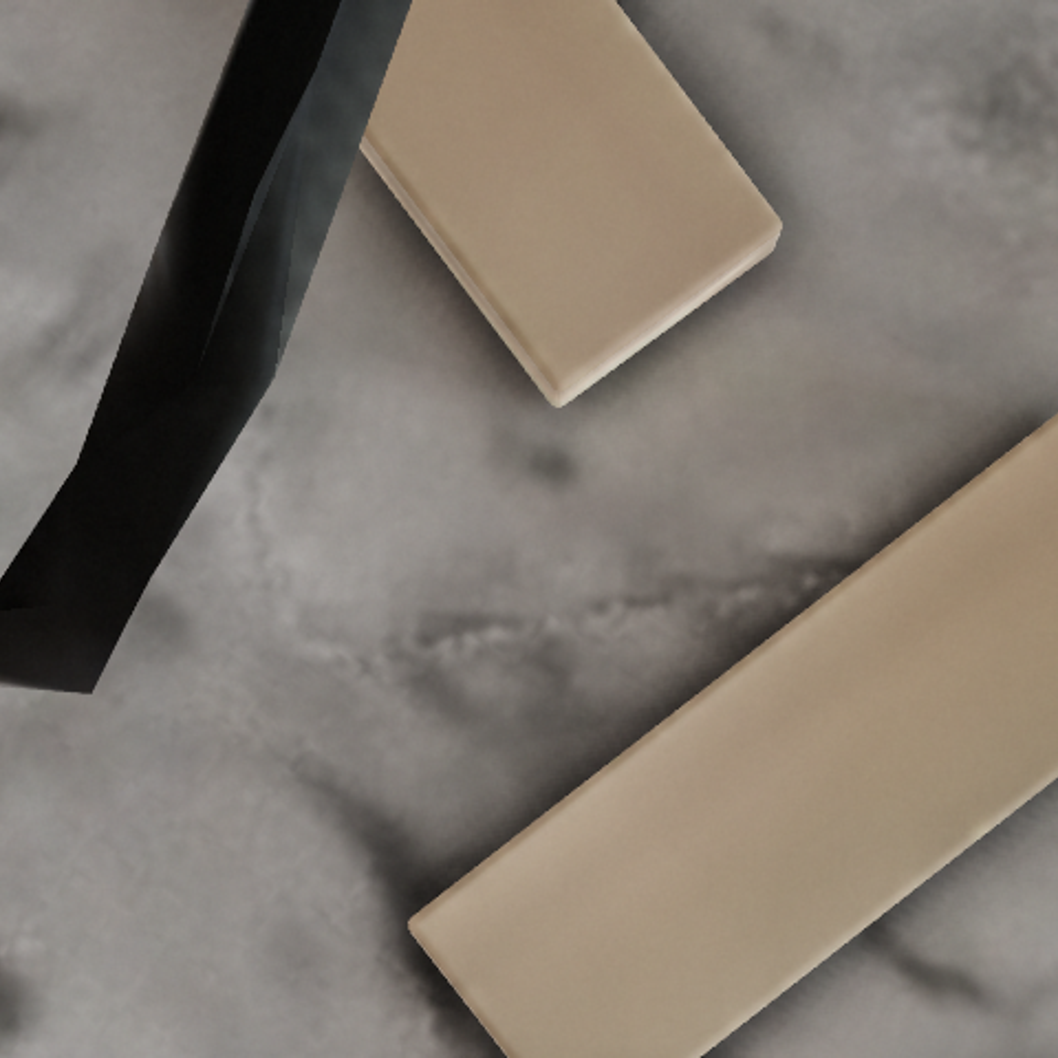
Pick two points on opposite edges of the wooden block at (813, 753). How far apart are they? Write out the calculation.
Actual size: about 2.5 cm
Opposite edges: (740, 659), (917, 886)
Size in pixels = sqrt((917 - 740)^2 + (886 - 659)^2) = 288 px
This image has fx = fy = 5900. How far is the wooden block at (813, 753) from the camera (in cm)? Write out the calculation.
Distance from the camera = focal length * actual size / size in pixels = 5900 * 2.5 / 288 = 51.2 cm
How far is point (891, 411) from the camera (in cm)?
53.5
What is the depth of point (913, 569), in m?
0.52
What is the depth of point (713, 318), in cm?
53.6
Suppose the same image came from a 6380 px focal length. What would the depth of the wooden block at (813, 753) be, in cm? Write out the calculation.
Distance from the camera = focal length * actual size / size in pixels = 6380 * 2.5 / 288 = 55.4 cm
